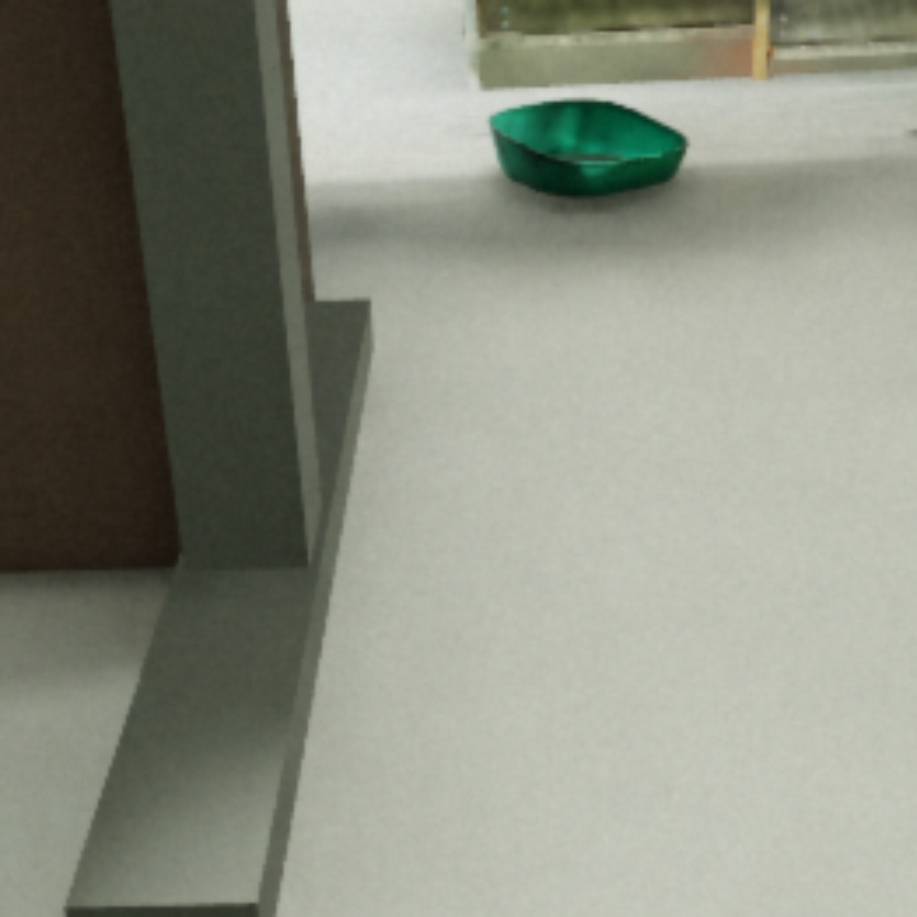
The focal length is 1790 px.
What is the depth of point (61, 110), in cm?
81.9
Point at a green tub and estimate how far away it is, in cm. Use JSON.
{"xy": [554, 134], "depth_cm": 149.6}
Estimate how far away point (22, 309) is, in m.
0.860
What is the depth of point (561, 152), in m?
1.499
